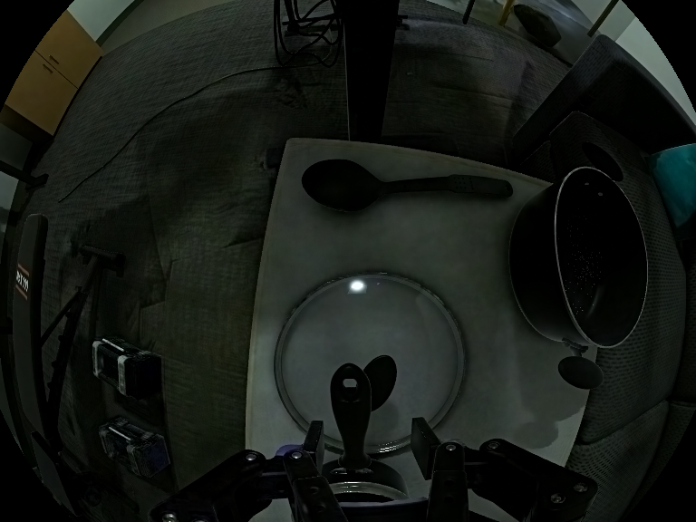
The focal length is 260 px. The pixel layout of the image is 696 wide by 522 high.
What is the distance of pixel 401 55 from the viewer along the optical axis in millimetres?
894

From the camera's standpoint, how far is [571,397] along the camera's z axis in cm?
27.3

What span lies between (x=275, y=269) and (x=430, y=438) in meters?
0.26

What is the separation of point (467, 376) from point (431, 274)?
0.14m

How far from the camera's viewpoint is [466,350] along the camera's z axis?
0.29 meters

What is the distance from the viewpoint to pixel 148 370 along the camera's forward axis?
64.6 cm

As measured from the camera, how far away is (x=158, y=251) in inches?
31.02

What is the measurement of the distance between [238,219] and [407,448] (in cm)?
77.6

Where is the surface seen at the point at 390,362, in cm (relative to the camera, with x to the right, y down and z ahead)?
(4.1, 9.8, 23.6)

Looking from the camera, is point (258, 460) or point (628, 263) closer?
point (258, 460)

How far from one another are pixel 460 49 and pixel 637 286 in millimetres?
1301

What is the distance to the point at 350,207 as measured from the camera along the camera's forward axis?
31.5 cm

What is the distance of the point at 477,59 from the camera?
894 mm

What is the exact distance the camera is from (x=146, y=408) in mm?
698

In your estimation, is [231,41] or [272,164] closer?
[272,164]

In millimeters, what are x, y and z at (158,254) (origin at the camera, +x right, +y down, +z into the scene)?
(-702, -25, 786)

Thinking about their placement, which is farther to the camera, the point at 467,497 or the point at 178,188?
the point at 178,188
